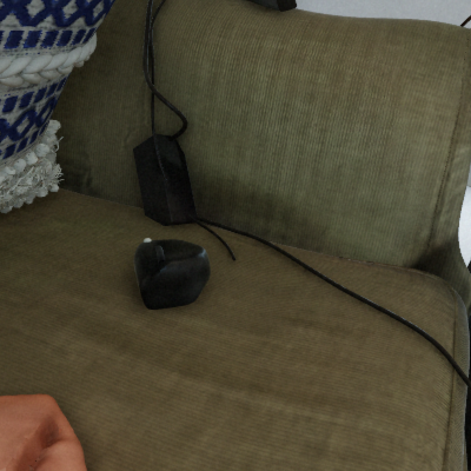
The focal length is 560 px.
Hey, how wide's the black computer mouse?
Approximately 6.8 cm.

